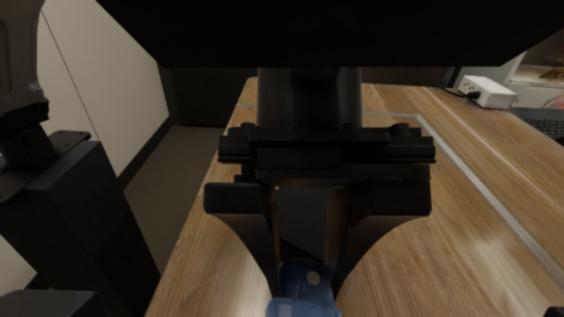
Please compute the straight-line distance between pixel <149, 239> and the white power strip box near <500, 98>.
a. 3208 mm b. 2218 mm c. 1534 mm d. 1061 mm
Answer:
c
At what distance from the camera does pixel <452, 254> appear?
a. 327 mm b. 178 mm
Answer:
a
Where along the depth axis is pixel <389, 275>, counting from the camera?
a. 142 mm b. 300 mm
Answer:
b
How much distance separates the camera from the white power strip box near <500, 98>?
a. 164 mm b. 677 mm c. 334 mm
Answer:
b
